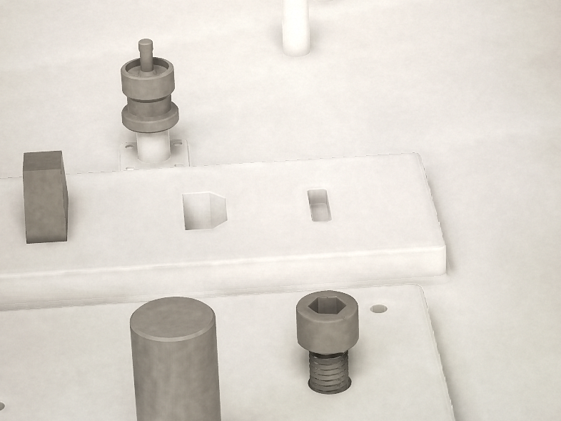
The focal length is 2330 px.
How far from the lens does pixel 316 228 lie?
0.55m

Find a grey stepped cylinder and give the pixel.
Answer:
[158,116]

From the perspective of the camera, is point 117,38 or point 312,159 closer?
point 312,159

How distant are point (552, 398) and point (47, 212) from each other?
128mm

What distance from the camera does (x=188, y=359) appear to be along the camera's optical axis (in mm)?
428

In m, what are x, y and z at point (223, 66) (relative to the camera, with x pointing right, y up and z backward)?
(-0.016, 0.040, -0.649)

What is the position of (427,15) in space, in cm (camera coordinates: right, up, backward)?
(4.3, 5.7, -67.6)

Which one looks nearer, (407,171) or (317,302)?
(317,302)

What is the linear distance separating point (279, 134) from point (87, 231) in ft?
0.27

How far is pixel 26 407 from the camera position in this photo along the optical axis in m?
0.48

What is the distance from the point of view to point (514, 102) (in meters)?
0.62

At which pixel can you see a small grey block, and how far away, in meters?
(41,196), 0.542 meters

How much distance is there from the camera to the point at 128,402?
0.48 meters

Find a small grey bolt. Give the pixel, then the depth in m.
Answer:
(330, 345), 0.474 m

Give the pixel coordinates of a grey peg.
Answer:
[164,347]

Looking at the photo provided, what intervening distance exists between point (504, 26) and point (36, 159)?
17.7 centimetres

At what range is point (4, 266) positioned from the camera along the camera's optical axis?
0.53 metres

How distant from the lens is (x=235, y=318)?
0.51 m

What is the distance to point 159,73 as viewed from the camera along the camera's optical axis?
0.59 meters

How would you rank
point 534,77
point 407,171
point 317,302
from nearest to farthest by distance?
1. point 317,302
2. point 407,171
3. point 534,77

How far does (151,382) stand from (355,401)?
6.3 cm
